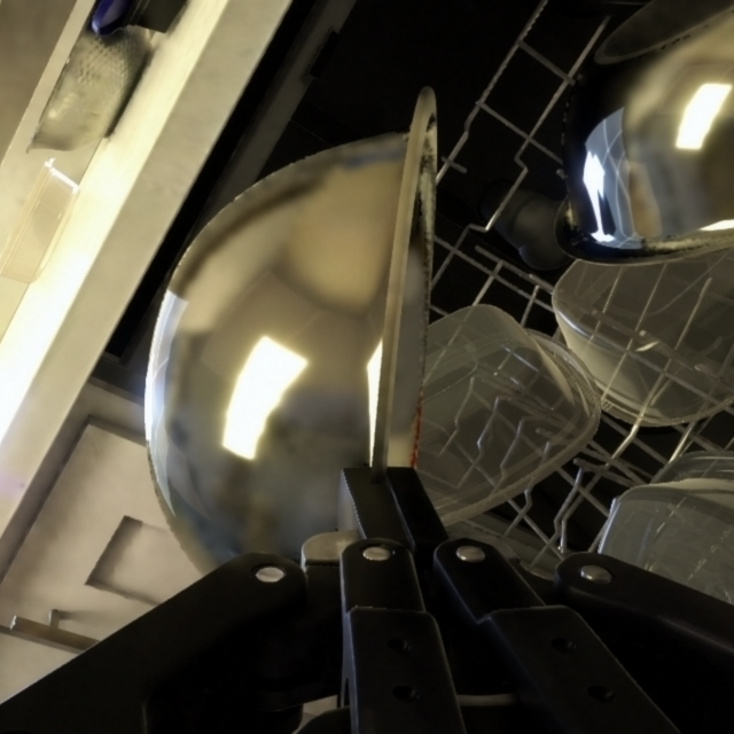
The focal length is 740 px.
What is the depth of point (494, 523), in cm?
79.7
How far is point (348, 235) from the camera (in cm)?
18.2
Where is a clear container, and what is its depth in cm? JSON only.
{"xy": [47, 197], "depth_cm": 97.2}
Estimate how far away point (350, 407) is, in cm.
16.9
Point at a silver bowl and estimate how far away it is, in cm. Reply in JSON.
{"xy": [321, 310], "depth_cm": 17.6}
